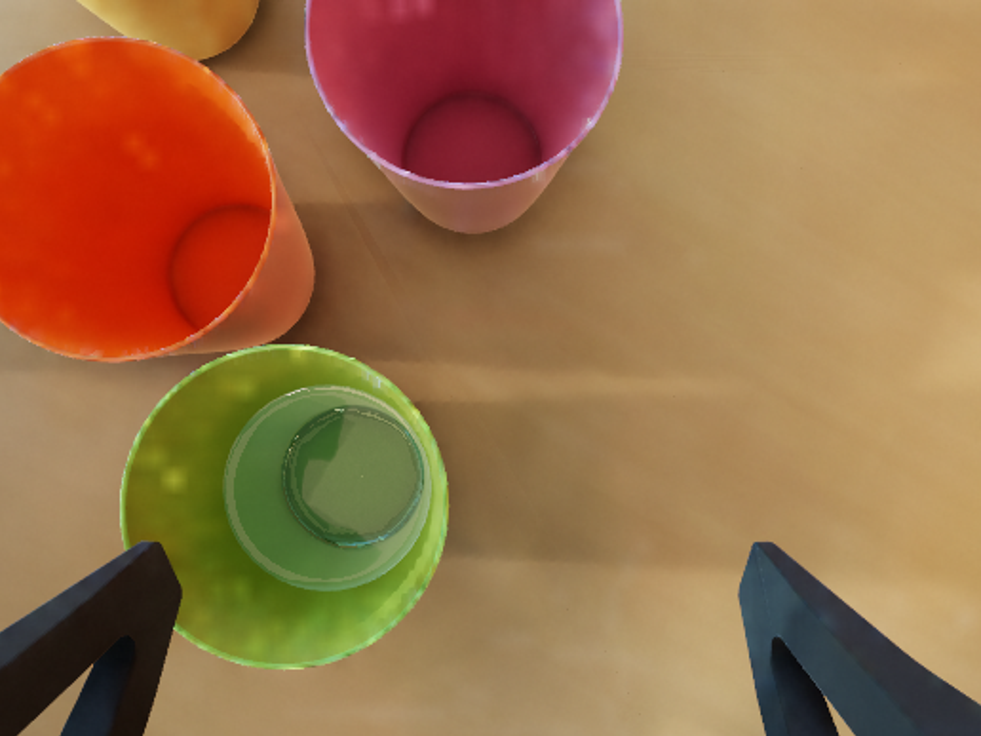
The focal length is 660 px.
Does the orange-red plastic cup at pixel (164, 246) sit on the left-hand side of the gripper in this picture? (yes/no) yes
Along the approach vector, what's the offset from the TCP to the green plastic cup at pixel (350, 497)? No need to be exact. 7 cm
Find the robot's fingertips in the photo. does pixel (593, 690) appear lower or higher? lower
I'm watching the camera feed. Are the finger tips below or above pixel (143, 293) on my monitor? below
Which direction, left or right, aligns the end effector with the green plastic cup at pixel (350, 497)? left
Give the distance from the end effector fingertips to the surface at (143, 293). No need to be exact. 17 cm
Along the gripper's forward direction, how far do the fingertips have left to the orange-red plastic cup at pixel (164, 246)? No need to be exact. 14 cm
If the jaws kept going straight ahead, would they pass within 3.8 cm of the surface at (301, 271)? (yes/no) no
